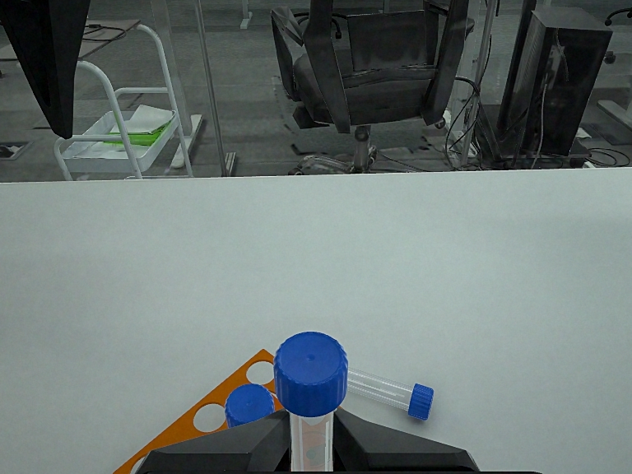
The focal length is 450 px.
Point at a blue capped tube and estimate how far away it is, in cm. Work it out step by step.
Location: (378, 392)
Endpoints: (374, 399), (382, 377)
Size in pixels = √((382 − 374)² + (399 − 377)²) = 23 px
Actual size ≈ 1.6 cm
Depth = focal length × actual size / size in pixels = 450 × 1.6 / 23 = 31.3 cm
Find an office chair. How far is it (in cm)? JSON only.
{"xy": [417, 62], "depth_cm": 125.2}
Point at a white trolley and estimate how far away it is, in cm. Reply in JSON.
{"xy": [121, 163], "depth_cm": 136.3}
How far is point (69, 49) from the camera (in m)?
0.187
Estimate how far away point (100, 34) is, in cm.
135.1
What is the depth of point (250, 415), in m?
0.189
